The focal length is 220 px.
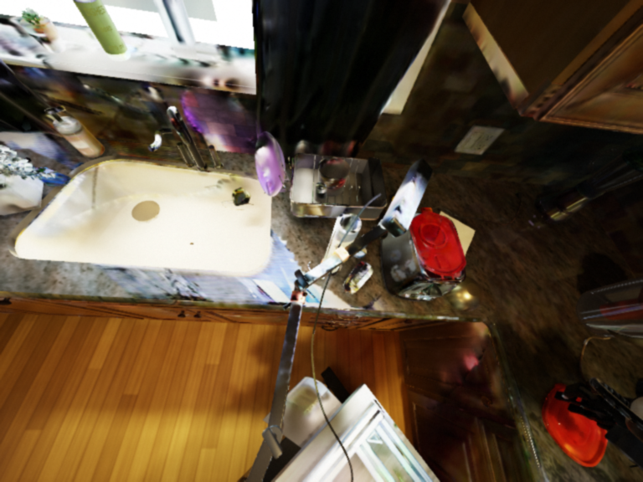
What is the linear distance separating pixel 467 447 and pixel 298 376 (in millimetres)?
891

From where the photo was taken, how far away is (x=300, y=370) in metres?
1.38

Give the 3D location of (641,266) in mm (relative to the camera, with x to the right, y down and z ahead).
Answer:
(1229, 98, 828)

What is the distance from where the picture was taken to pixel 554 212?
0.90 metres

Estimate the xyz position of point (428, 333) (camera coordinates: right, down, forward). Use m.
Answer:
(0.546, 0.473, 1.103)

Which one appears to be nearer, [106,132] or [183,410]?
[106,132]

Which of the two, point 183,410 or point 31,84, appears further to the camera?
point 183,410

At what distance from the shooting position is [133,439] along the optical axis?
1.16 m

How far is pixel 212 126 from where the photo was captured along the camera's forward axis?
0.81 metres

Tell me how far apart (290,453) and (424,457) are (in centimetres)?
66.9

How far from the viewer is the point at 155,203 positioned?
1015 millimetres

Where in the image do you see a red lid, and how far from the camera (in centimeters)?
(434, 238), 60.5 centimeters

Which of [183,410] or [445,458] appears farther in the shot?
[183,410]

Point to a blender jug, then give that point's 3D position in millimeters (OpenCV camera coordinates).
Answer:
(628, 173), at (1010, -222, 710)

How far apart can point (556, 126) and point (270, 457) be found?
48.82 inches

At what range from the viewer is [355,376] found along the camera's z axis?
1397 mm

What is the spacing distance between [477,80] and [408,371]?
55.28 inches

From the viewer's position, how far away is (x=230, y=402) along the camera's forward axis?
127.2 cm

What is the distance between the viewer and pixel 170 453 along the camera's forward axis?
45.34 inches
